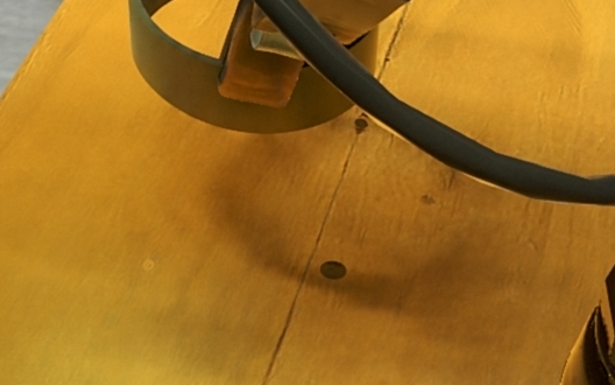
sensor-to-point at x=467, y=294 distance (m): 0.487
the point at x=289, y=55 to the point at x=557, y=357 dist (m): 0.139
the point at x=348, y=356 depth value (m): 0.467
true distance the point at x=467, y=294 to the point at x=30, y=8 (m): 1.665
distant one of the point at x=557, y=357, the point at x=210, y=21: point at x=210, y=21
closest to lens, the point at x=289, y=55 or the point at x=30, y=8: point at x=289, y=55
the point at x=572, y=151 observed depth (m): 0.540
